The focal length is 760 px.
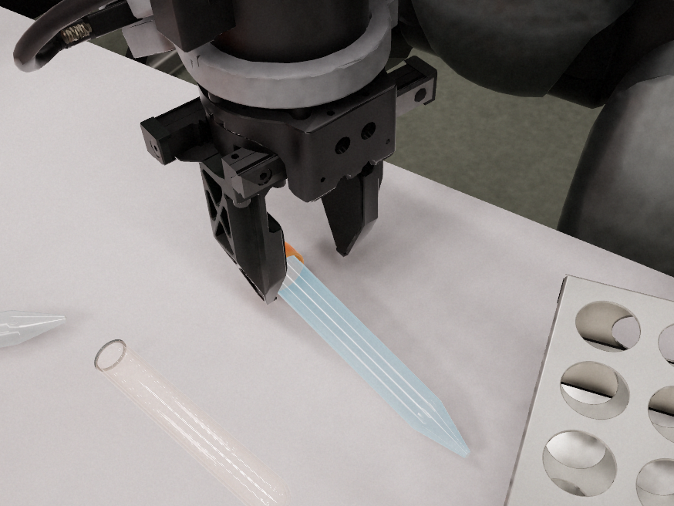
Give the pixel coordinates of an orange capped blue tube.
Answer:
(424, 412)

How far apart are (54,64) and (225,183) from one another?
0.276 meters

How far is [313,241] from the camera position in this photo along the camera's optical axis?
13.95 inches

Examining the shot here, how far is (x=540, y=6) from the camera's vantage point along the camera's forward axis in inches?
15.28

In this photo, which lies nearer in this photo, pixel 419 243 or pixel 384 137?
pixel 384 137

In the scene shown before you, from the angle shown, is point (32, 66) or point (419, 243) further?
point (419, 243)

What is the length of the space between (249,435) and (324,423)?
1.14 inches

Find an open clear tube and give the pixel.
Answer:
(157,399)

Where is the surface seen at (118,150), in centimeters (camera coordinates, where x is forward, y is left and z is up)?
(40.3, 11.5, 5.4)

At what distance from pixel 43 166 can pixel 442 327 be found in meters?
0.226

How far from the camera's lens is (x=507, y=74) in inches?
17.00

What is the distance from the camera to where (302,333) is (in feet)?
1.052

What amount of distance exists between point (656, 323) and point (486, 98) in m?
1.306

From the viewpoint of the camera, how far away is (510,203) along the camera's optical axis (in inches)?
50.88

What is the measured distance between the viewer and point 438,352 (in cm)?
31.1

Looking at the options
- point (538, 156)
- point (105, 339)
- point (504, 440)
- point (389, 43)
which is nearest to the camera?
point (389, 43)

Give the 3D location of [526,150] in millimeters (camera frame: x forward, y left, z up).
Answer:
(1377, -340, 185)

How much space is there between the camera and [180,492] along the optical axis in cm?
27.7

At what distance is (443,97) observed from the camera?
148.6cm
